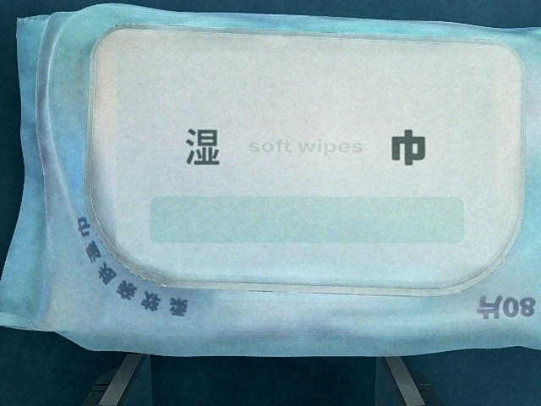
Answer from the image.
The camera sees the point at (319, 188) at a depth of 0.16 metres.
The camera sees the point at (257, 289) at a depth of 0.16 metres.
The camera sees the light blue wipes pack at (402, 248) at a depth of 0.16 metres.
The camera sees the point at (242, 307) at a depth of 0.17 metres.
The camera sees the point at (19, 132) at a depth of 0.24 metres.
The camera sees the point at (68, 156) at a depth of 0.17 metres.
